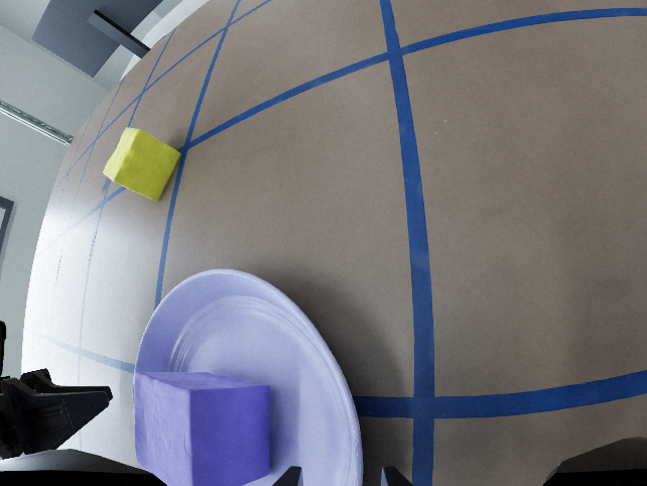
Q: Looking at the image, how far left or right of the fingertips is the yellow block at x=128, y=163?
A: 8.4 inches to the left
Q: Q: fingertip offset to the spot at pixel x=478, y=311 in gripper frame?
A: 2.6 inches to the right, 2.0 inches up, 1.9 inches forward
Q: The yellow block at x=128, y=163: how far in front of the fingers, along the direction the hand points?
A: 7.2 inches
